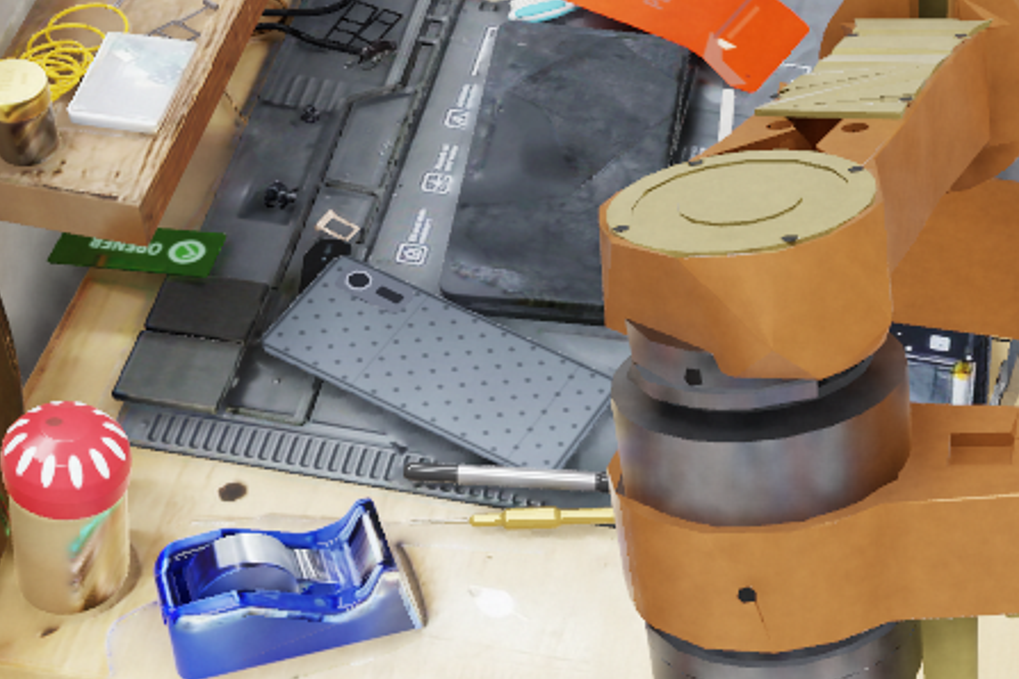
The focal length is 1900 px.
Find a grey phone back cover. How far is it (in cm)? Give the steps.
Pixel: (514, 418)
Edge pixels: (296, 300), (587, 435)
Size in pixels = √((587 − 296)² + (435 − 300)²) = 321 px
Physical size ≈ 15.7 cm
Distance = focal length × physical size ÷ size in pixels = 1900 × 15.7 ÷ 321 = 92.9 cm
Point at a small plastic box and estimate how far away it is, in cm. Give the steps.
Pixel: (128, 87)
Edge pixels: (84, 75), (182, 89)
Size in pixels = √((182 − 84)² + (89 − 75)²) = 99 px
Physical size ≈ 4.2 cm
Distance = focal length × physical size ÷ size in pixels = 1900 × 4.2 ÷ 99 = 80.6 cm
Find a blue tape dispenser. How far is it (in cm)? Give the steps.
Pixel: (365, 588)
Edge pixels: (162, 615), (398, 560)
Size in pixels = √((398 − 162)² + (615 − 560)²) = 242 px
Physical size ≈ 9.7 cm
Distance = focal length × physical size ÷ size in pixels = 1900 × 9.7 ÷ 242 = 76.2 cm
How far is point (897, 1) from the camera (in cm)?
47.0
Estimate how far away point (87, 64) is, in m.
0.808
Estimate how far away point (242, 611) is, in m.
0.760
